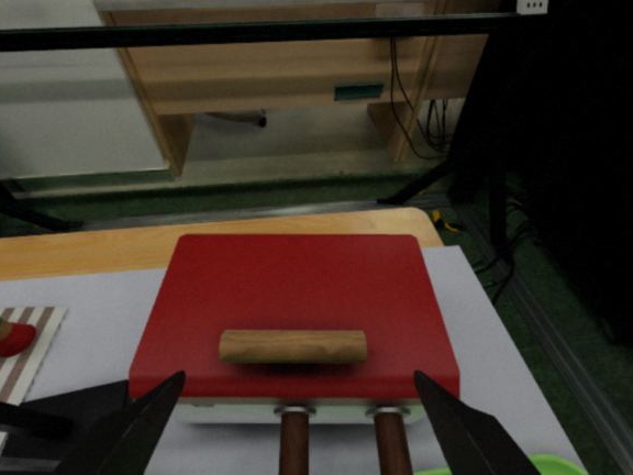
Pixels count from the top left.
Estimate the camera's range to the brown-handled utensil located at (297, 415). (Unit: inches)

Looks like 7.3 inches.

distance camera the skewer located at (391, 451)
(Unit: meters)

Roughly 0.175 meters from the viewpoint.

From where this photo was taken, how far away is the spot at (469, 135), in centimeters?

It's about 122.6 centimeters away.

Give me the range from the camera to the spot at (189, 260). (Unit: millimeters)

The spot at (189, 260) sits about 222 millimeters away.

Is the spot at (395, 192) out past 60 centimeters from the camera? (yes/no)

yes

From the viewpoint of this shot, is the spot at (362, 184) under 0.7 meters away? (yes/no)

no

